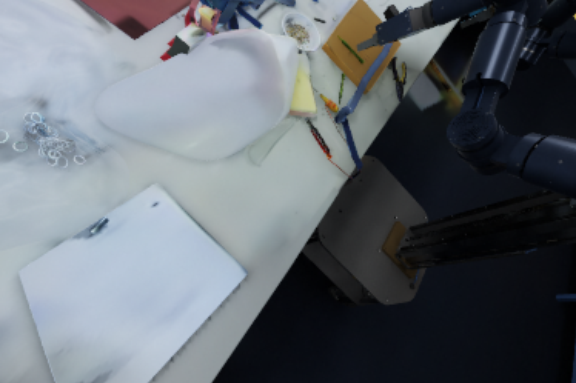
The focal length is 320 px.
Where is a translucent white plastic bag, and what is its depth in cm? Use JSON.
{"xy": [185, 114], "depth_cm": 57.0}
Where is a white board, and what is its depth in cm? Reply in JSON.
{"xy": [168, 277], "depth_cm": 51.4}
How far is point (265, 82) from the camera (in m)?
0.631
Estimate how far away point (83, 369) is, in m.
0.434
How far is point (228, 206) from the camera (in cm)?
60.4
